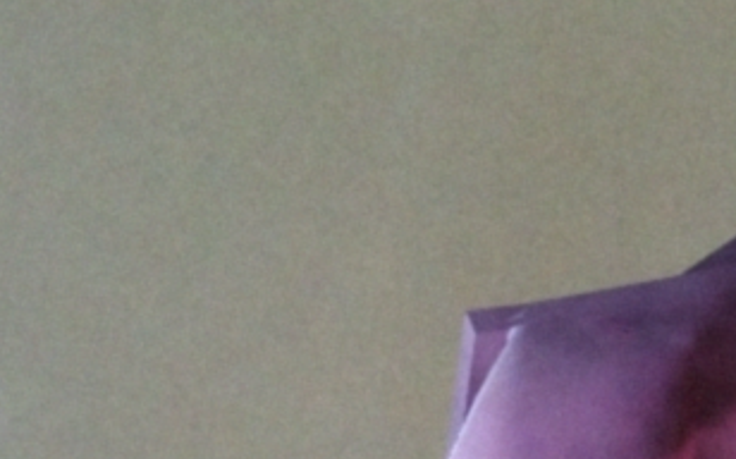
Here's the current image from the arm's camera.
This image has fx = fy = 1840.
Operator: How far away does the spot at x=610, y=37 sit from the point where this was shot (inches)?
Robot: 16.5
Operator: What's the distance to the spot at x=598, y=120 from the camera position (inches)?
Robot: 16.6
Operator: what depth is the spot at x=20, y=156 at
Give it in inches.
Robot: 15.1
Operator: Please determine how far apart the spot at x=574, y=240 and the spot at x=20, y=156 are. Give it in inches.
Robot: 5.0
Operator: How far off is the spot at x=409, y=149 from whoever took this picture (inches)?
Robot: 16.1
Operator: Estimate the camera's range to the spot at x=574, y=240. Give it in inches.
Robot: 16.6
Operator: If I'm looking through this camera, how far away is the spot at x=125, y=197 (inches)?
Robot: 15.4
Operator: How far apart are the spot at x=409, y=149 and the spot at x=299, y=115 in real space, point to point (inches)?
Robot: 1.0
